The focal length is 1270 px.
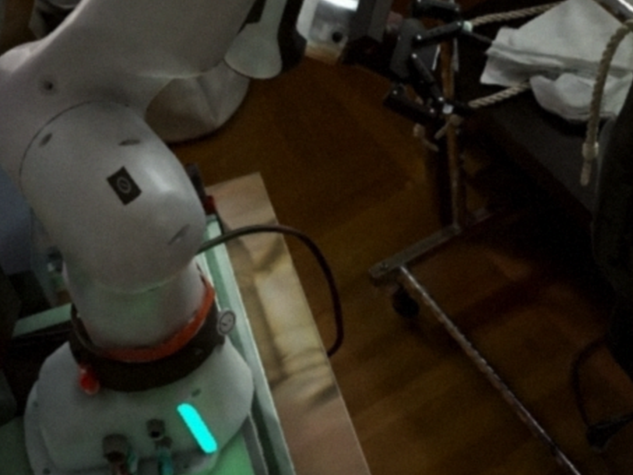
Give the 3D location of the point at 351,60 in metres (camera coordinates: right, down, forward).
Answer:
(0.040, -0.200, 1.438)

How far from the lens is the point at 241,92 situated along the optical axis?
2.66 meters

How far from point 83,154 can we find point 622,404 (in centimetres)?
138.5

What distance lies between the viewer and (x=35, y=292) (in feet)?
4.40

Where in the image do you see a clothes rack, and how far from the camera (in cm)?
[507, 203], 222.8 cm

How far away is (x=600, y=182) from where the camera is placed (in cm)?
102.3

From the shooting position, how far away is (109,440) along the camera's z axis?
114.9 centimetres

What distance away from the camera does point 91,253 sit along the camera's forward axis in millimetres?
900

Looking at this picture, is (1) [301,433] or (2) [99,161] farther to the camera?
(1) [301,433]

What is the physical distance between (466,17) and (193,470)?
1.11 m

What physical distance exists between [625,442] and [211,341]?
1.10 m

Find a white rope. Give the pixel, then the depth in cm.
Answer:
(590, 151), 151.3 cm

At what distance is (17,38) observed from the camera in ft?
9.56

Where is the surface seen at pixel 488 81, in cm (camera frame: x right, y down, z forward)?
(26.3, -23.8, 194.7)

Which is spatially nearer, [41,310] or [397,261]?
[41,310]

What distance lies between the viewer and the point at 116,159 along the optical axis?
0.91 metres

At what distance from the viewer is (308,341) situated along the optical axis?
132.5cm

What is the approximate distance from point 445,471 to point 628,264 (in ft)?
3.46

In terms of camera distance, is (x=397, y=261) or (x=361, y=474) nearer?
(x=361, y=474)
